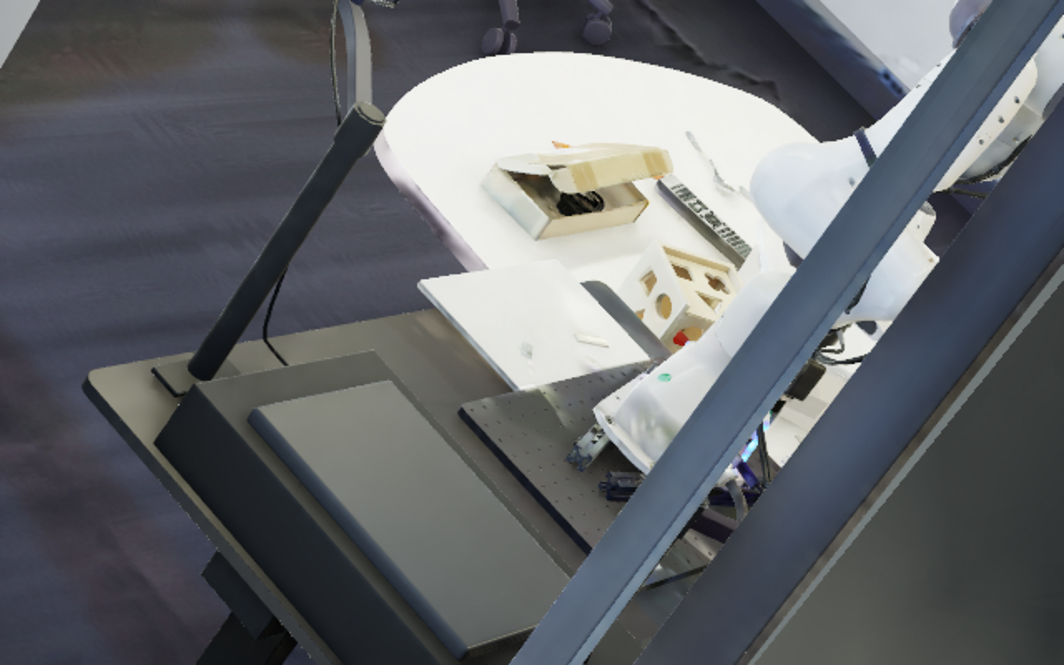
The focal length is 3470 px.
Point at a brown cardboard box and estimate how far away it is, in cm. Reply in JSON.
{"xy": [589, 192], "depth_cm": 496.0}
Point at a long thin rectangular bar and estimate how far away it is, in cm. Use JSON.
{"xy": [733, 255], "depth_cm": 508.0}
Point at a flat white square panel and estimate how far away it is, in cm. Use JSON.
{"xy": [516, 310], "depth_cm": 427.8}
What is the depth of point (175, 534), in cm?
516.4
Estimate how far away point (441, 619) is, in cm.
347.5
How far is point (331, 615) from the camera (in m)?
3.518
